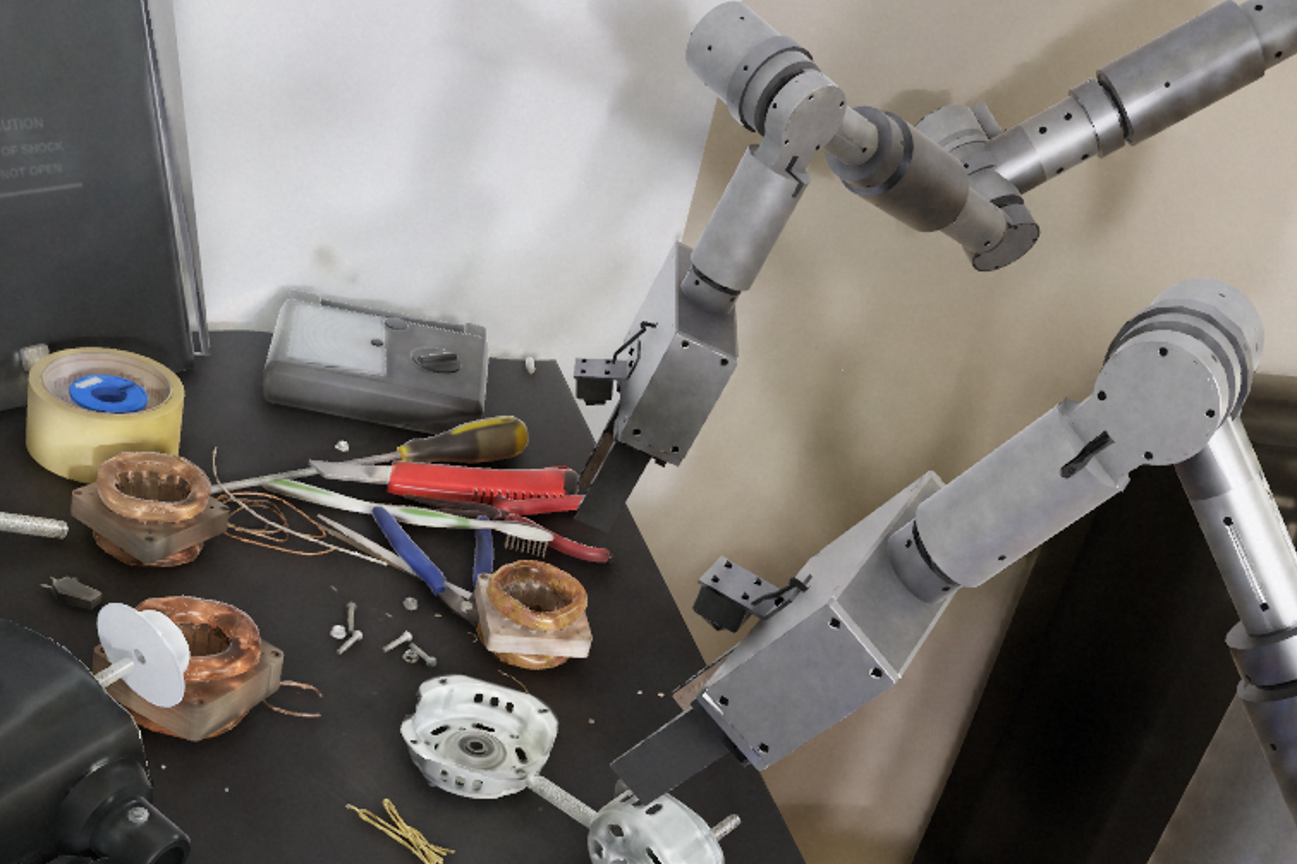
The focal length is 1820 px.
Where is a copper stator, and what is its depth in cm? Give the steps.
Pixel: (150, 519)
Edges: (107, 460), (195, 558)
Size in pixels = √((195 − 107)² + (558 − 460)²) = 132 px
Real size ≈ 8.0 cm
Depth = focal length × real size ÷ size in pixels = 1820 × 8.0 ÷ 132 = 110.3 cm
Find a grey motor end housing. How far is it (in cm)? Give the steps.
Pixel: (456, 744)
Edges: (405, 715), (546, 762)
Size in pixels = √((546 − 405)² + (762 − 715)²) = 149 px
Real size ≈ 8.5 cm
Depth = focal length × real size ÷ size in pixels = 1820 × 8.5 ÷ 149 = 103.8 cm
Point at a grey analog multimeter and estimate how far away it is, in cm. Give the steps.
Pixel: (423, 382)
Edges: (271, 344), (485, 385)
Size in pixels = √((485 − 271)² + (385 − 344)²) = 218 px
Real size ≈ 15.9 cm
Depth = focal length × real size ÷ size in pixels = 1820 × 15.9 ÷ 218 = 132.7 cm
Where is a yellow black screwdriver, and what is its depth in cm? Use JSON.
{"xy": [499, 438], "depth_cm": 134.5}
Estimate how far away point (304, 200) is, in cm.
141.8
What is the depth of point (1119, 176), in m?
1.674
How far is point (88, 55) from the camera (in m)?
1.226
